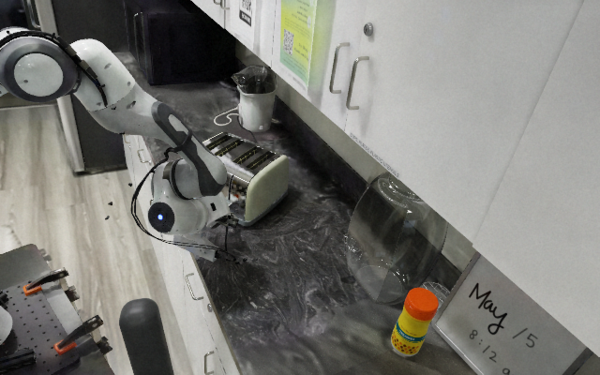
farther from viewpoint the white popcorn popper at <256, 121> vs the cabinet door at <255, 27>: the white popcorn popper
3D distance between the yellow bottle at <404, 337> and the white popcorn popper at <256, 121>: 1.13 m
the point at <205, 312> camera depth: 1.26 m
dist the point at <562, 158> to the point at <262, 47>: 0.93 m
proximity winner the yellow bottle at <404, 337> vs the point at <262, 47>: the yellow bottle at <404, 337>
